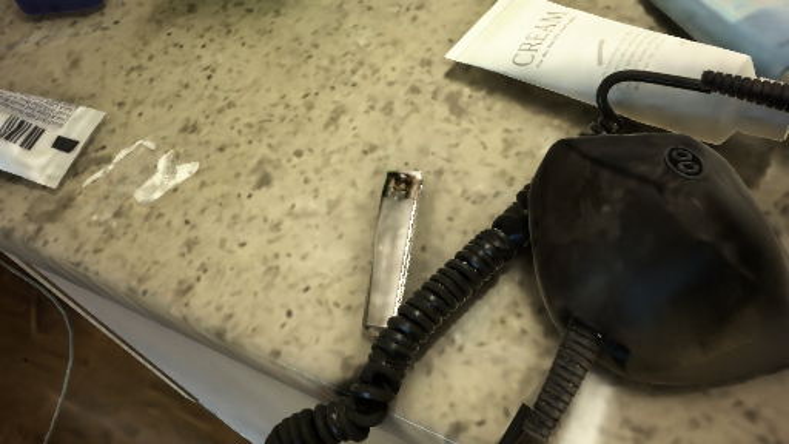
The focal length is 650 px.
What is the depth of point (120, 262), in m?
0.217
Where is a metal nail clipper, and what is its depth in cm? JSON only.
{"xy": [382, 270], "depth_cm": 19.5}
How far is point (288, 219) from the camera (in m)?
0.219
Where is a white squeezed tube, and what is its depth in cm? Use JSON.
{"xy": [43, 153], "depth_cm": 24.1}
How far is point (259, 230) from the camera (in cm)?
21.8
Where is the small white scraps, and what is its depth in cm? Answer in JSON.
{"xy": [148, 178], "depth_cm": 23.4}
